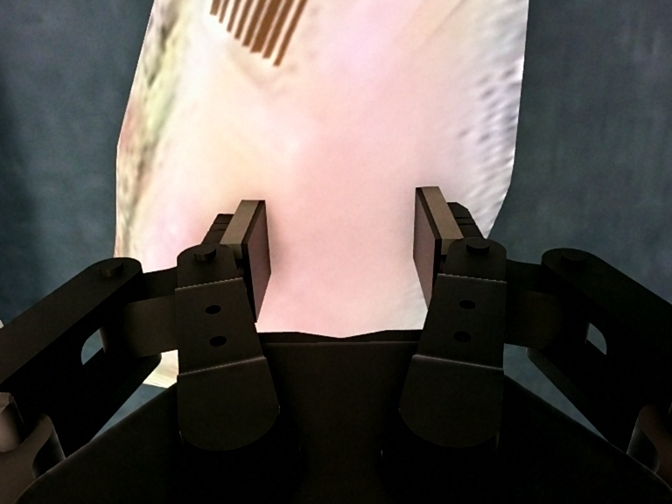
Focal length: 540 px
Q1. Report the depth value at point (x=354, y=75). (in cm)
A1. 13.8 cm.

Q2. From the camera's point of view, is point (x=360, y=339) or point (x=225, y=446) farther away?
A2. Point (x=360, y=339).

Q3. Could you estimate how far point (x=387, y=140) is from the camera? (in cm)
A3. 14.5 cm.

Q4. Find the depth of point (x=302, y=234). (in cm)
A4. 15.2 cm.

Q5. how much deeper in the frame is point (x=514, y=62) than point (x=216, y=448)
(in cm)
A5. 8.9 cm.

